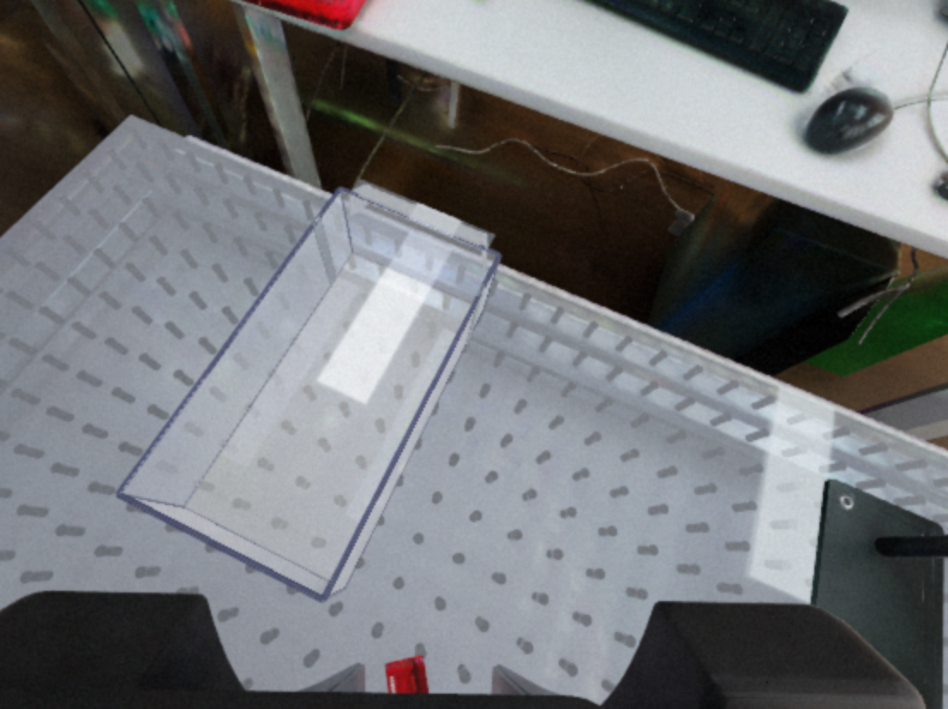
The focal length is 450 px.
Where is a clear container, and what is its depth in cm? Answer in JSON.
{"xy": [340, 336], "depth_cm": 29.1}
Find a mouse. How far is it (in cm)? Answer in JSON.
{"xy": [854, 110], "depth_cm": 44.4}
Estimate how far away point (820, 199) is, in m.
0.455
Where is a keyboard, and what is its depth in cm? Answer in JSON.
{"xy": [739, 28], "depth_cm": 52.4}
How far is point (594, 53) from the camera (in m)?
0.506
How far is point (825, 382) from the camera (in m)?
1.183
